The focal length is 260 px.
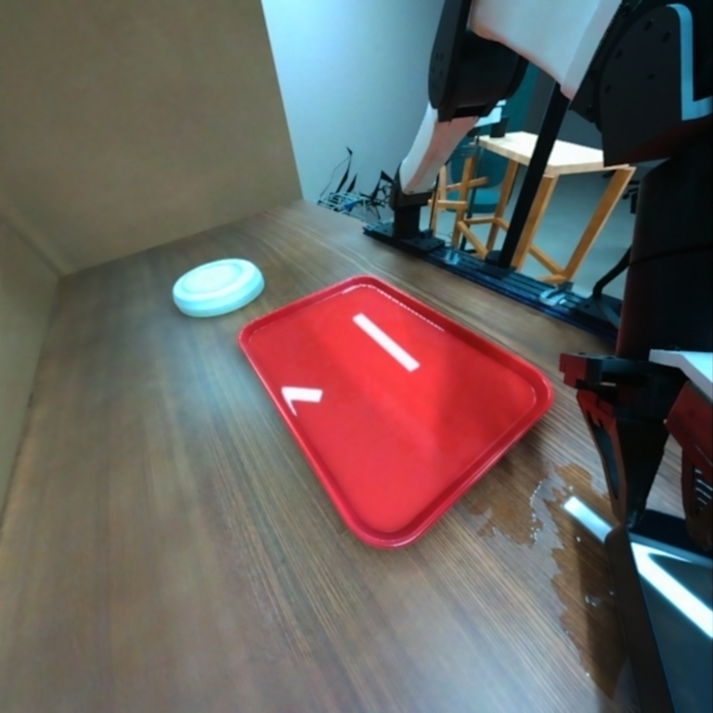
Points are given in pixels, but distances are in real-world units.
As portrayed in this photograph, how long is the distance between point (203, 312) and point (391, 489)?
1.541ft

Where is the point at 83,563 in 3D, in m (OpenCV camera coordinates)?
(-0.258, 0.195, 0.245)

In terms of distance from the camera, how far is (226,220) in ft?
2.989

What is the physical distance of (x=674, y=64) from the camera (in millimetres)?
114

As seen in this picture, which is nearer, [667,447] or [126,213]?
[667,447]

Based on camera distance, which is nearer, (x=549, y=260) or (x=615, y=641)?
(x=615, y=641)

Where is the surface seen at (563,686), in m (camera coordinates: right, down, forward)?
(0.139, 0.222, 0.175)

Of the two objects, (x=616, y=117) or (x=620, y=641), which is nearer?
(x=616, y=117)

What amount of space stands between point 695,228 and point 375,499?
28.5 cm

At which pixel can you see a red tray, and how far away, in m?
(438, 409), 0.326 m

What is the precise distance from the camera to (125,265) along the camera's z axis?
0.730 m

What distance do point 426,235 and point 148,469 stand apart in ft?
2.173

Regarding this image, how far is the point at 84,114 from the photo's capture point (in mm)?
616

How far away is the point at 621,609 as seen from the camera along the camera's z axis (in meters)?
0.191

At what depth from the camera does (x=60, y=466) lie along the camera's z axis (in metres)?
0.316

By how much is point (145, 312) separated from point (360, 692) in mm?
665

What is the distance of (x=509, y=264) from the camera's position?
1.617 feet

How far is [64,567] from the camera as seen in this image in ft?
0.801
